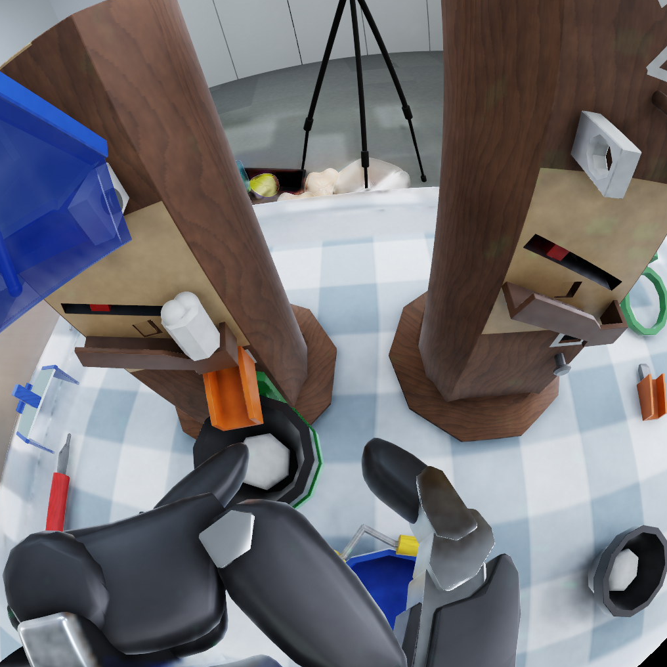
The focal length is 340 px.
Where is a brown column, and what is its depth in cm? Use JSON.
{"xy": [526, 157], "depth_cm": 7.4}
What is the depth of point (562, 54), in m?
0.047
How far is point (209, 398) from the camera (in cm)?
15.2
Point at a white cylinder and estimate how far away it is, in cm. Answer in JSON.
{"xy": [195, 324], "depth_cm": 12.1}
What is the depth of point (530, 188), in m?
0.079
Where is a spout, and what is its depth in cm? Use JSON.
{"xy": [230, 391], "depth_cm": 16.3}
